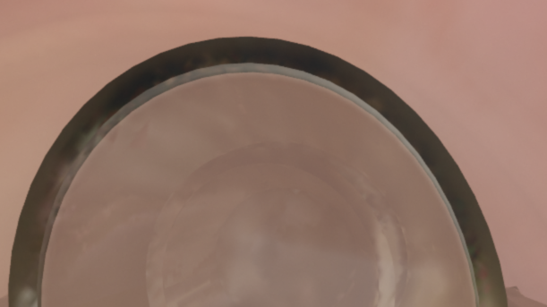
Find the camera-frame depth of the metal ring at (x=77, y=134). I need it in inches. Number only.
3.2

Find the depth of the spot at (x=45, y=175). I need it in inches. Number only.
3.1

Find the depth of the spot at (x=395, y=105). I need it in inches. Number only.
3.3

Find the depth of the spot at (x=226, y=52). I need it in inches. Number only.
3.3

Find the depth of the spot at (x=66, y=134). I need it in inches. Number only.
3.1

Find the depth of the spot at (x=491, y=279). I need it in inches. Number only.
3.1

